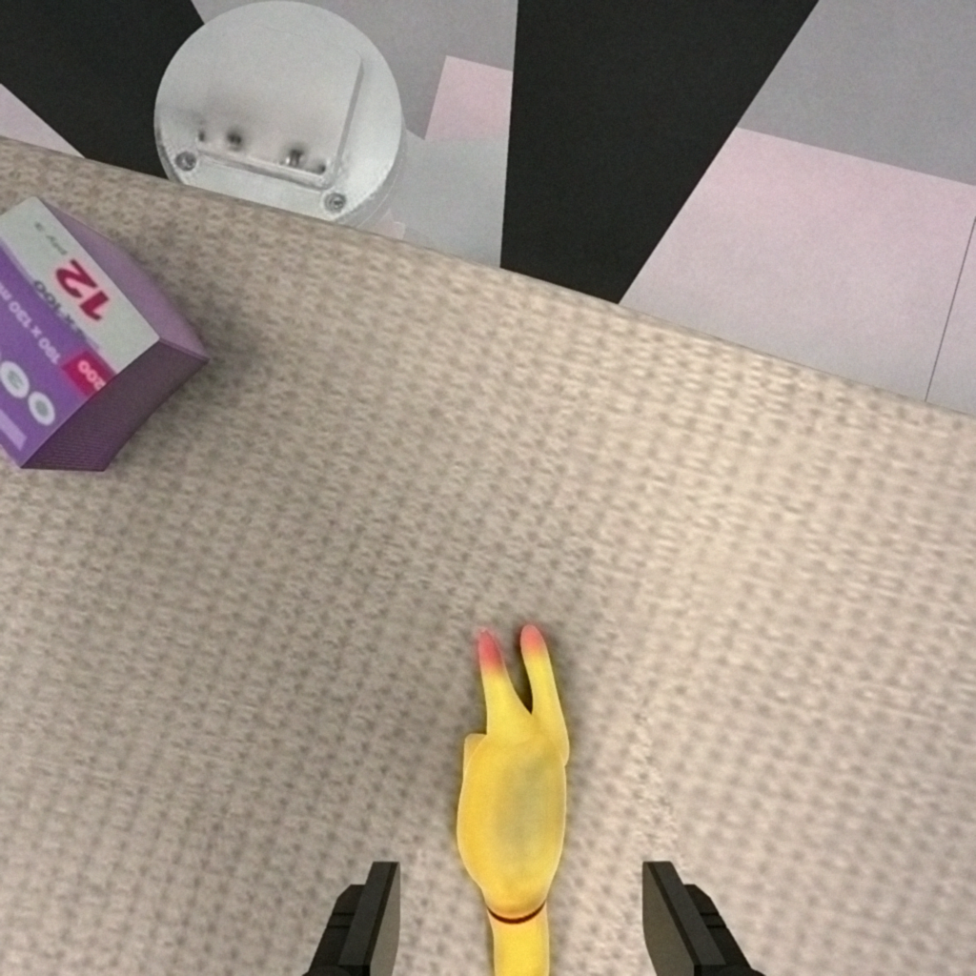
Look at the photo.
> After going 50 cm forward, am I still short of pixel (521,117)?
A. Yes
B. No
B
> Which ways, and how much each, should the gripper shift so its fingertips land on the yellow rubber chicken?
right: 0.7 cm, up: 0.1 cm and forward: 4.8 cm
> Depth of pixel (578,159) from the viewer?
A. 42.0 cm
B. 22.8 cm
A
> how much further does the gripper need to advance to be level with pixel (507,800)
A. 4.8 cm
B. 2.4 cm
C. 1.2 cm
D. 9.5 cm
A
